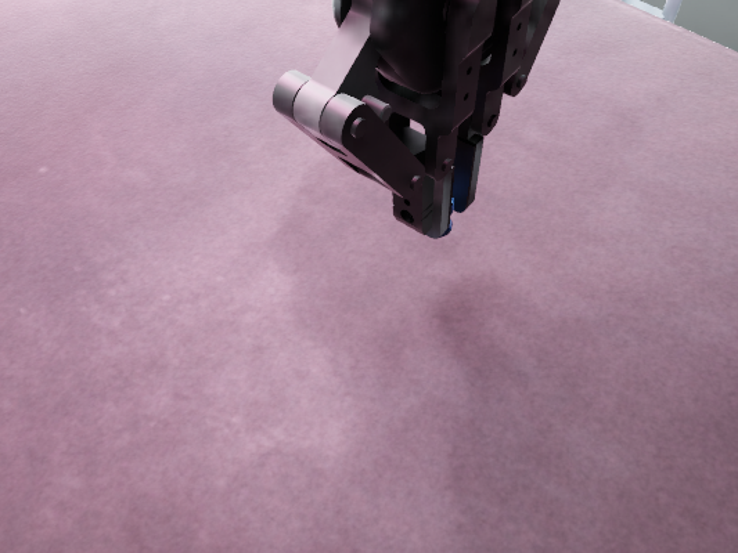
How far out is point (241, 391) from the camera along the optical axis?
0.244m

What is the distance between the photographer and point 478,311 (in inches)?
10.45

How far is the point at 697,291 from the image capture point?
0.269 metres

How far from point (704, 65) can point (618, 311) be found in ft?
0.636

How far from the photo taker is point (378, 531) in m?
0.211

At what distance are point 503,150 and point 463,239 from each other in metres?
0.067

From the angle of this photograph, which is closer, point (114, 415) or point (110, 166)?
point (114, 415)

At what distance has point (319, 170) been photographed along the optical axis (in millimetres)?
321

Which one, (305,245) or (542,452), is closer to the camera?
(542,452)

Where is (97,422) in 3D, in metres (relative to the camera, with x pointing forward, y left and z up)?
(0.237, 0.106, -0.057)

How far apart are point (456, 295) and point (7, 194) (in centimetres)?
23.8

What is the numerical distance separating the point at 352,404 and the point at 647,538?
11.0cm

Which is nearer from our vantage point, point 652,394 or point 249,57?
point 652,394

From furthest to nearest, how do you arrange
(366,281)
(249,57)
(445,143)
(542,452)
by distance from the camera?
(249,57) → (366,281) → (542,452) → (445,143)

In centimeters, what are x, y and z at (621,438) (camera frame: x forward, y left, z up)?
(23.0, -9.2, -6.0)

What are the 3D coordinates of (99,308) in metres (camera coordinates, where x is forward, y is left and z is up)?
(0.270, 0.120, -0.015)

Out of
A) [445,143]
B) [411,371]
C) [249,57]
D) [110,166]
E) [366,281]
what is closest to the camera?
[445,143]

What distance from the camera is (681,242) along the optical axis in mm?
286

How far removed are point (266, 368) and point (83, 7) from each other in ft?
1.093

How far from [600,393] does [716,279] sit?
0.267ft

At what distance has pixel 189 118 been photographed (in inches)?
13.82

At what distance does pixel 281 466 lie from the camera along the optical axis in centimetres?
22.5

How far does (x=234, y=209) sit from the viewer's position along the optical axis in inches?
12.04
